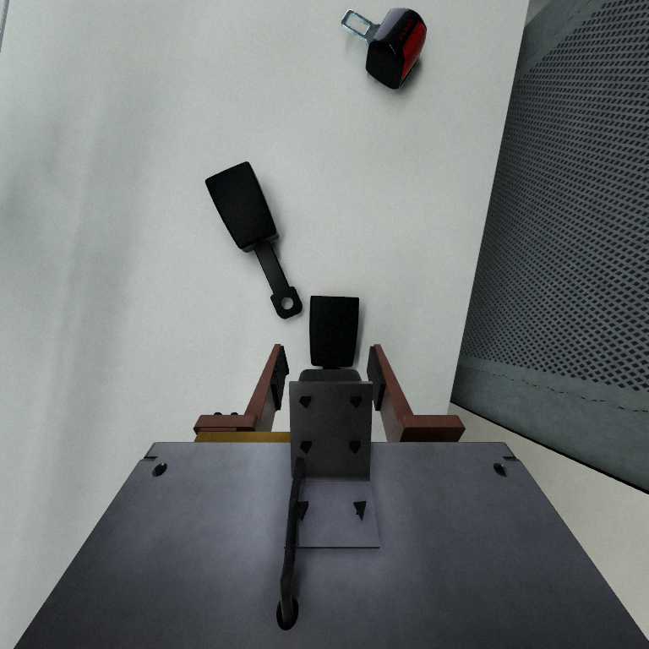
* **the spot at pixel (x=550, y=5) depth estimate:** 0.23 meters
* **spatial distance the spot at pixel (x=71, y=157) to the black seat belt buckle at pixel (x=333, y=345):** 0.37 meters
* **the black seat belt buckle at pixel (x=333, y=345) camera distance:** 0.22 meters
* **distance from camera to the spot at pixel (x=263, y=52):** 0.25 meters
* **the spot at pixel (x=71, y=157) depth:** 0.25 meters
* **viewer distance to the spot at pixel (x=284, y=117):** 0.25 meters
